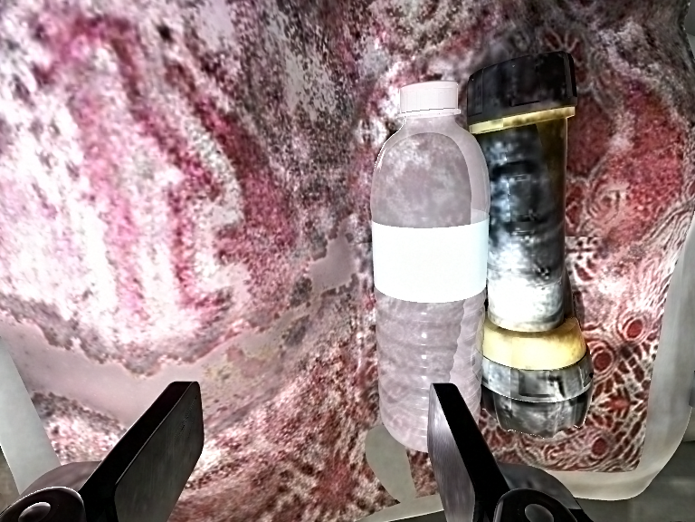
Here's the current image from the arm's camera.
how to center the jaws on the clear plastic bottle seen at (434, 203)? left or right, up or down, how much
Report lengths in cm. Use signs: + is left and down.
=> -4.8, -5.2
Point the gripper at the spot at (313, 160): going by the camera picture, up or down?
=> up
What lateral offset separates the spot at (660, 448) from the gripper's fingertips in cm? Count left as positive.
=> -26.3
The spot at (205, 501): nearer than 20 centimetres to the end effector's fingertips? (yes/no)
=> yes
How far must I push the gripper forward so the fingertips line up with the clear plastic bottle seen at (434, 203) in cm?
=> 7.2
